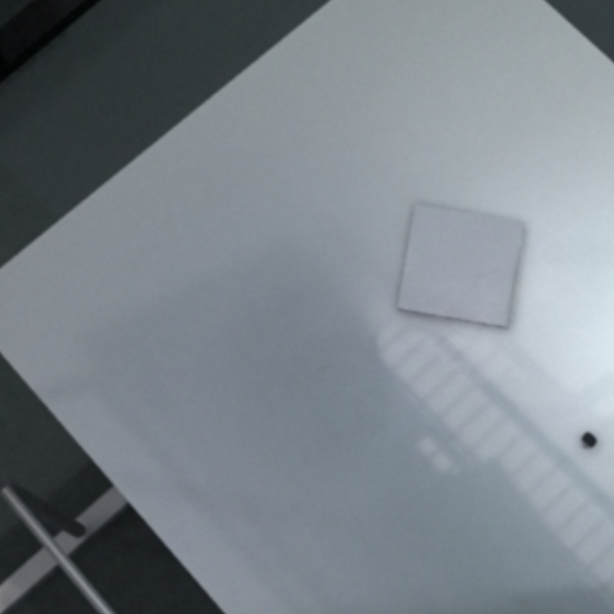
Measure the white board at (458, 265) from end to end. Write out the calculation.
Physical span ≈ 13.5 cm
Opposite edges: (405, 257), (516, 275)
Span in the image = √((516 - 405)² + (275 - 257)²) = 112 px
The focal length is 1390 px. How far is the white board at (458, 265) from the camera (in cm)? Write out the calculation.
Distance = focal length · physical span / span in the image = 1390 · 13.5 / 112 = 167.5 cm
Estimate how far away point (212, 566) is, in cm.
156.4
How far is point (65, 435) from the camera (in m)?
2.373
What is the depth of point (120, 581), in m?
2.289
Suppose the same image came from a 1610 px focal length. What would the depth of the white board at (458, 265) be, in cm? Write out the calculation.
Distance = focal length · physical span / span in the image = 1610 · 13.5 / 112 = 194.1 cm
